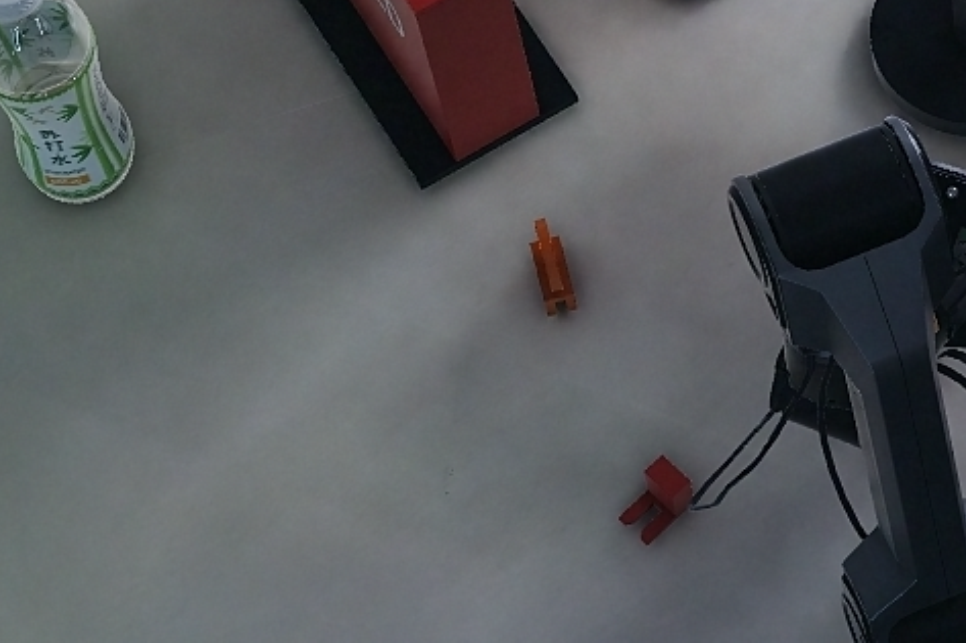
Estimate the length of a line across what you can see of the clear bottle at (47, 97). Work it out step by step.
Real span: about 6.0 cm
Endpoints: (6, 114), (101, 76)
Span in pixels = sqrt((101 - 6)^2 + (114 - 76)^2) = 102 px
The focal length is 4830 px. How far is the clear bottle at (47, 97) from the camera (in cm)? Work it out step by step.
Distance = focal length * real span / span in pixels = 4830 * 6.0 / 102 = 284.1 cm
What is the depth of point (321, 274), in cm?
288.1
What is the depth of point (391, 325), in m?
2.86
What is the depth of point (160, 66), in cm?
295.4
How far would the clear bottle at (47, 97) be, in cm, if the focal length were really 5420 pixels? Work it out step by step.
Distance = focal length * real span / span in pixels = 5420 * 6.0 / 102 = 318.8 cm
